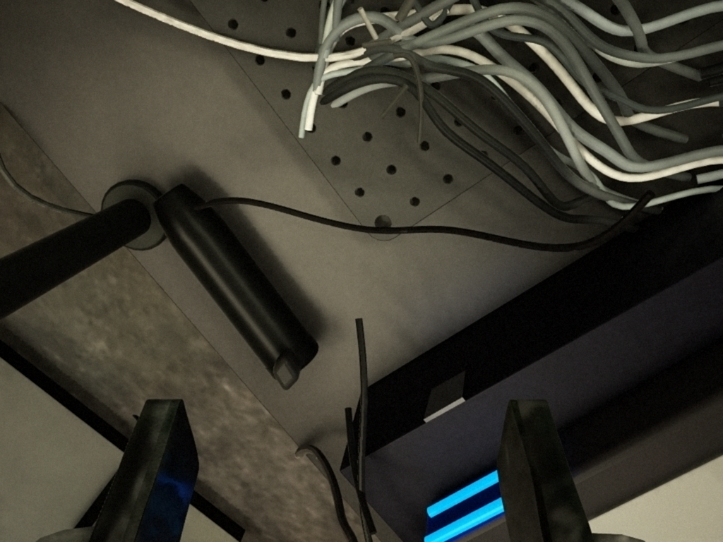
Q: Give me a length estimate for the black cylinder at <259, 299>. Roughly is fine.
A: Around 0.15 m
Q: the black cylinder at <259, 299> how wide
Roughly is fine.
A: Around 0.04 m
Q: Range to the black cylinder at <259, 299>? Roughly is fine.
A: Around 0.42 m
